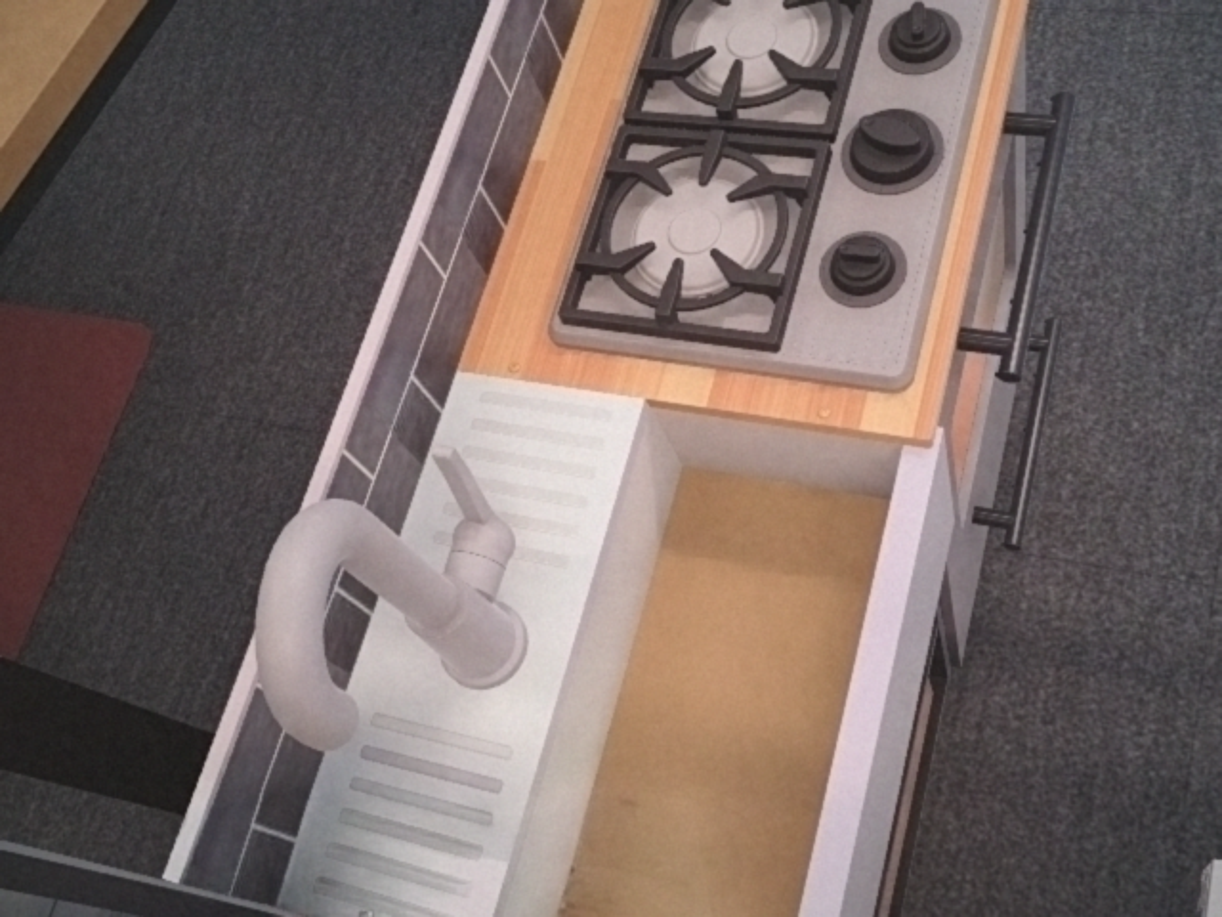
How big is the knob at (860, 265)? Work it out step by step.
True size: about 3.5 cm
Endpoints: (831, 265), (895, 265)
Size in the image = 895 - 831 = 64 px
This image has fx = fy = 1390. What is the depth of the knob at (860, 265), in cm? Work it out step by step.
Distance from the camera = focal length * true size / size in the image = 1390 * 3.5 / 64 = 76.0 cm
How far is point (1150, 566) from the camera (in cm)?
119.8
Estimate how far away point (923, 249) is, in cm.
76.9
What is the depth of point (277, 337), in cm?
154.7
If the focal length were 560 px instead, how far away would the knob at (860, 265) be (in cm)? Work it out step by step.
Distance from the camera = focal length * true size / size in the image = 560 * 3.5 / 64 = 30.6 cm
